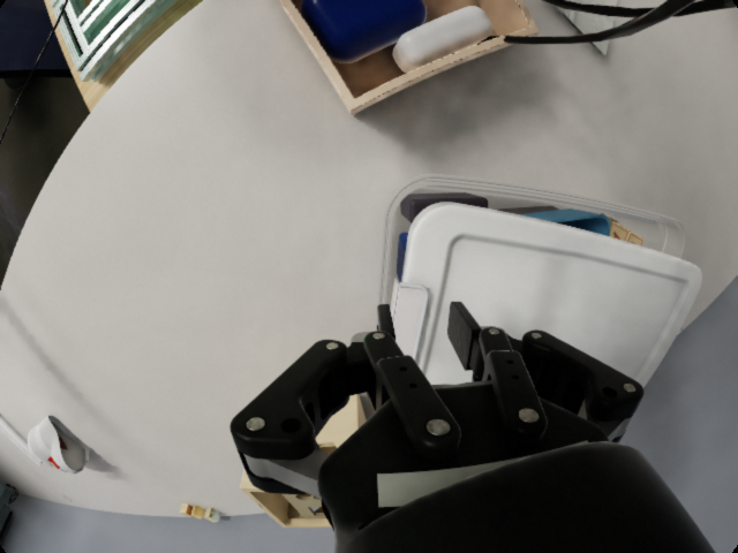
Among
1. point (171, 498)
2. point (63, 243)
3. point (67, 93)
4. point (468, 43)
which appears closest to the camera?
point (468, 43)

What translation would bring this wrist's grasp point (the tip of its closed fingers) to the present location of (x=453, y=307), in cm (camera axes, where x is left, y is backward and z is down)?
(-1.7, 1.0, -0.7)

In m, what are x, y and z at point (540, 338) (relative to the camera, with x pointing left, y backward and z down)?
(-0.072, -0.117, 0.026)

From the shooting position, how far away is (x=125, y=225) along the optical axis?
27.6 centimetres

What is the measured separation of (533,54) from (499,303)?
24.3cm

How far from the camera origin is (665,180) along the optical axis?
27.8 cm

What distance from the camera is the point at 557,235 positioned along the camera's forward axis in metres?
0.203

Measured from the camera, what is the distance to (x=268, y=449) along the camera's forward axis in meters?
0.071

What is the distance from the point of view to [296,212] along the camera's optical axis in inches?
11.29

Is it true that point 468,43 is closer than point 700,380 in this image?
Yes

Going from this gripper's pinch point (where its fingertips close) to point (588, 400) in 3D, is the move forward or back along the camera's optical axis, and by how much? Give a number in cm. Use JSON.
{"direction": "back", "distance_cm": 8.8}

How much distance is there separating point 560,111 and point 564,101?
12mm

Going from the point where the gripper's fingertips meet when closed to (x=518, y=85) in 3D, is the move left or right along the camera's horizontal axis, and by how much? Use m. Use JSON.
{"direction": "right", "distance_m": 0.115}

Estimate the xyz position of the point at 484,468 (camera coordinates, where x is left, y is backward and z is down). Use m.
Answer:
(-0.028, -0.062, 0.046)

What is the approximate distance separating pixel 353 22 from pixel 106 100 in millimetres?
271

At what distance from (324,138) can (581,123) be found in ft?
0.879

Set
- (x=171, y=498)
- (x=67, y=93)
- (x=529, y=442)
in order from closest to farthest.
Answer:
(x=529, y=442) → (x=171, y=498) → (x=67, y=93)

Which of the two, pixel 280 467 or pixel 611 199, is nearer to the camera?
pixel 280 467

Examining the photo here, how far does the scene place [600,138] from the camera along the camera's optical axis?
259mm

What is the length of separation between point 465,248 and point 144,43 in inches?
19.93

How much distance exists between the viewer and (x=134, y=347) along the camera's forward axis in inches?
13.84

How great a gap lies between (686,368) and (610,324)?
410 mm

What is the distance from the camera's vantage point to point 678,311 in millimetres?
224

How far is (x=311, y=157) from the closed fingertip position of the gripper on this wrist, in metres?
0.178

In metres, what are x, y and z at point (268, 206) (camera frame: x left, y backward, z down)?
(0.095, -0.282, -0.066)

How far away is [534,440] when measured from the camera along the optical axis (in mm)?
65
